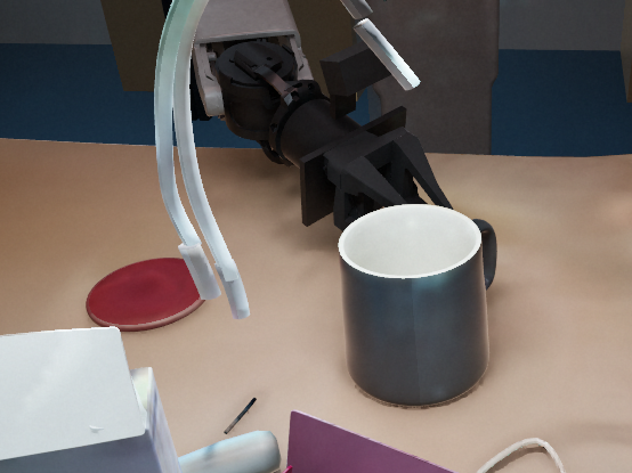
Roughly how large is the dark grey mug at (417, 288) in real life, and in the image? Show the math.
Physical size ≈ 13.2 cm
Opposite edges: (417, 204), (417, 406)
Size in the image = 406 − 204 = 202 px
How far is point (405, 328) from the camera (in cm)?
46.3
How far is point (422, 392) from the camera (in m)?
0.488
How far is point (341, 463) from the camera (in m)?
0.256
